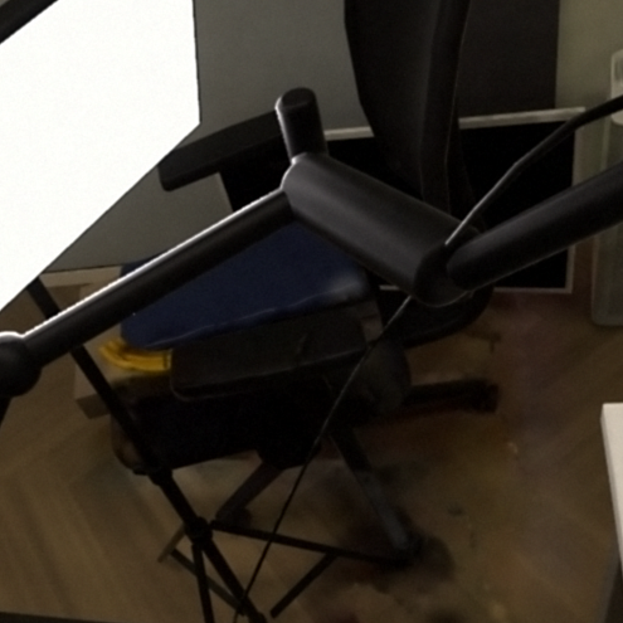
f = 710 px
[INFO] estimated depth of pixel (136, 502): 1.61 metres
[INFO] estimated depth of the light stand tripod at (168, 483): 0.94 metres
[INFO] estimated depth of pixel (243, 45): 1.64 metres
